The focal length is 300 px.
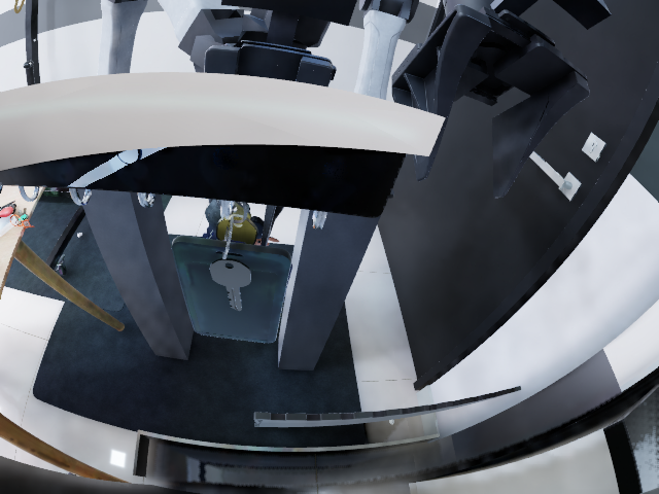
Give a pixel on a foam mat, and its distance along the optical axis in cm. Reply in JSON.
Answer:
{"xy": [362, 415], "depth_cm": 46.5}

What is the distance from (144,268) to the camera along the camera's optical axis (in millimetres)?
632

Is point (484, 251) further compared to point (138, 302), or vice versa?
point (484, 251)

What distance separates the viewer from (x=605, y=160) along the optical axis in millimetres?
432

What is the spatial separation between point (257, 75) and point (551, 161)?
76.7cm

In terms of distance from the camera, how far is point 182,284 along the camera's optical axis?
0.17m

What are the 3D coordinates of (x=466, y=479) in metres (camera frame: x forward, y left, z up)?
(0.550, -0.359, -0.606)

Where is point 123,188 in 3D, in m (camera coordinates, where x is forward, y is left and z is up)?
(0.110, 0.093, 0.026)

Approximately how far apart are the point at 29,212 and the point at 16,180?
0.58 metres

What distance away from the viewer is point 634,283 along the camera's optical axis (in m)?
0.35

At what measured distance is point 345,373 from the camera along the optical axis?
113.4cm

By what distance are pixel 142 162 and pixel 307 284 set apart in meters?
0.62

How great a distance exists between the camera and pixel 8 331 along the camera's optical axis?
2.515 feet

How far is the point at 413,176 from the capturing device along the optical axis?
1.42m

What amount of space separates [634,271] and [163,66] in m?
2.05

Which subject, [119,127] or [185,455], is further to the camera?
[185,455]

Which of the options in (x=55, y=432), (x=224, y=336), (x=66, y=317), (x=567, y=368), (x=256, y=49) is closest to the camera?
(x=256, y=49)

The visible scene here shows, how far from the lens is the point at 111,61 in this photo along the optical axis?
31.4 cm
